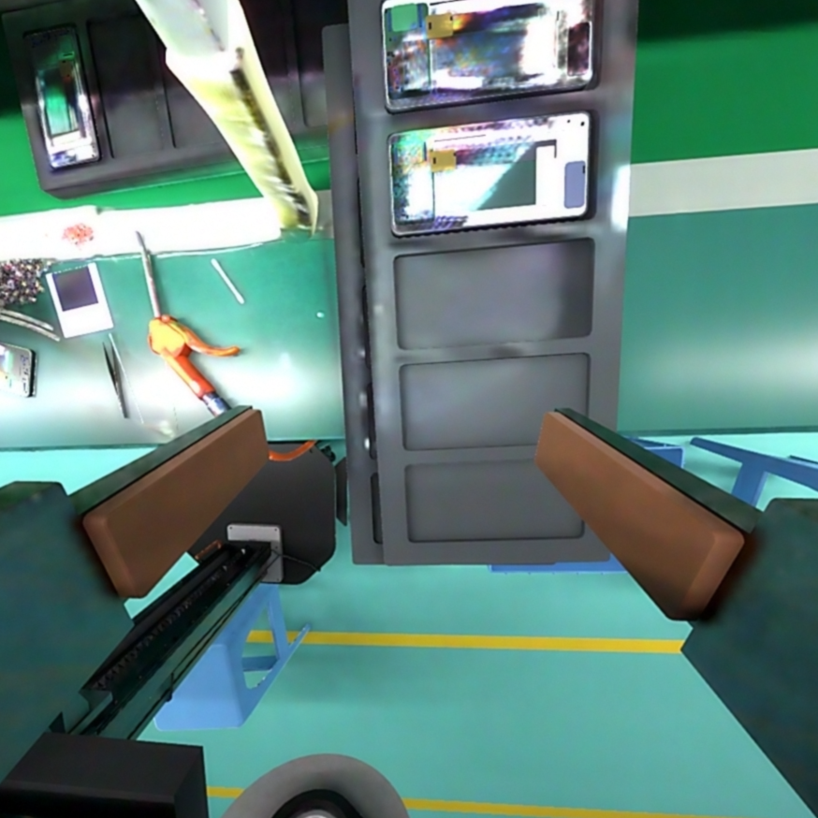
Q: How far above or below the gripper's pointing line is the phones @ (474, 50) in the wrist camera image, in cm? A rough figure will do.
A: 22 centimeters up
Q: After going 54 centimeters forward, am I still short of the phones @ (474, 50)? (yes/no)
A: no
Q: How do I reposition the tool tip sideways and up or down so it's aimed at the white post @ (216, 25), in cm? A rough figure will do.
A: 14 centimeters to the left, 22 centimeters up
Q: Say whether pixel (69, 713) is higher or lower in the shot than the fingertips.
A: lower
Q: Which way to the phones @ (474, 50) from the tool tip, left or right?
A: right
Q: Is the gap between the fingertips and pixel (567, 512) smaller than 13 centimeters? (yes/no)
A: no
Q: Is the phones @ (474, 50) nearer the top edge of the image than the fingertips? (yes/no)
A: yes
